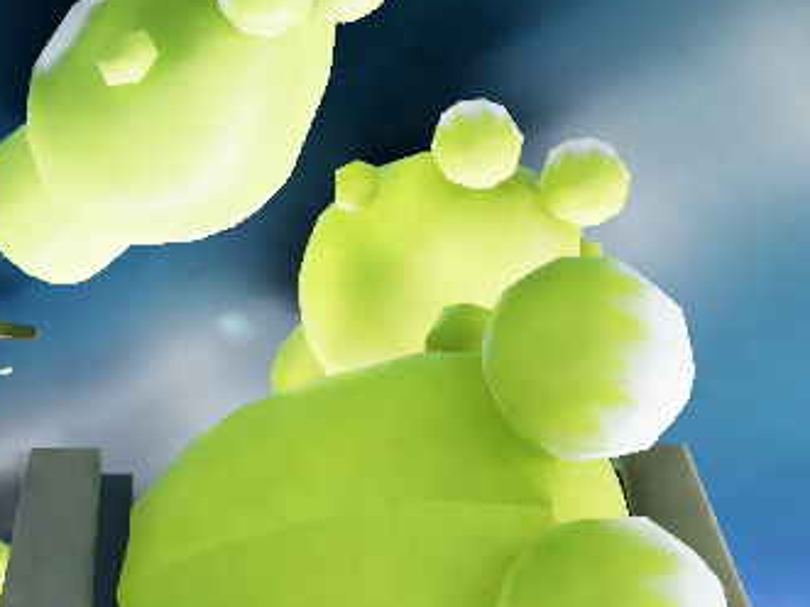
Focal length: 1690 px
Distance from the fingertips to the green toy frog near (152, 128): 8.1 centimeters.
